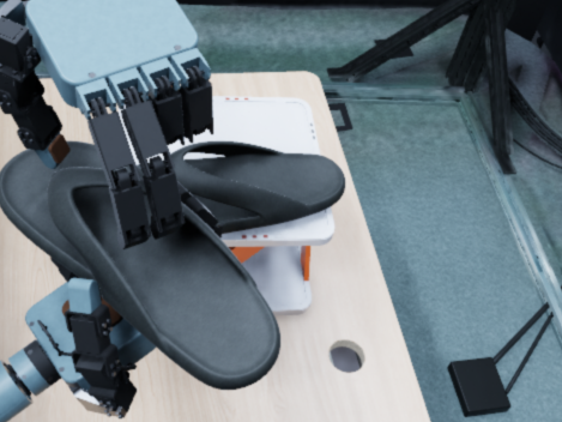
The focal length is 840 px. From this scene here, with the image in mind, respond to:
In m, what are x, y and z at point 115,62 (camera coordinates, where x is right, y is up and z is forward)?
(-0.119, 0.106, 0.609)

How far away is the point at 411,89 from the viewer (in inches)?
91.87

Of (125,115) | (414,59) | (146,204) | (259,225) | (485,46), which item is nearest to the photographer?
(125,115)

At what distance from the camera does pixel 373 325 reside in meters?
1.160

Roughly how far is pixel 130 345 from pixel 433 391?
1.182m

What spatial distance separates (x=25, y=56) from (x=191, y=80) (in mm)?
120

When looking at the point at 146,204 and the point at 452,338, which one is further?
the point at 452,338

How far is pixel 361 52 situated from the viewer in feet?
8.045

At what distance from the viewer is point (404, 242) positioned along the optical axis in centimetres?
203.1

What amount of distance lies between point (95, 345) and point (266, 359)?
0.455 ft

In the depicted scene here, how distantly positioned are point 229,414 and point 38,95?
529 millimetres

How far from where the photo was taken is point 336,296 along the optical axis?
1.181 m

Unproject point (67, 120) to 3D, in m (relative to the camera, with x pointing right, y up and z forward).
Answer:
(-0.331, 0.140, 1.315)

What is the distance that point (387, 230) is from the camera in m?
2.047

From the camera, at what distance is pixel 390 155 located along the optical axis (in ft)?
7.245

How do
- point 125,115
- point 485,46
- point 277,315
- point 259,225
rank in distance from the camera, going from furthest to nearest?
point 485,46 → point 277,315 → point 259,225 → point 125,115

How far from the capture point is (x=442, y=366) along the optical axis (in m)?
1.830

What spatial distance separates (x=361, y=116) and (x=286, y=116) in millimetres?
1165

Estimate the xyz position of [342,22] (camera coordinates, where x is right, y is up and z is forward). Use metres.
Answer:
(0.182, 0.561, 2.525)

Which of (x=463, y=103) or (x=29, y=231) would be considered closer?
(x=29, y=231)

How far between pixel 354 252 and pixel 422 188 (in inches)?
37.67

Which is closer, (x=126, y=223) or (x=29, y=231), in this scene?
(x=126, y=223)

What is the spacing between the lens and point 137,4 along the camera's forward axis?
64.1cm
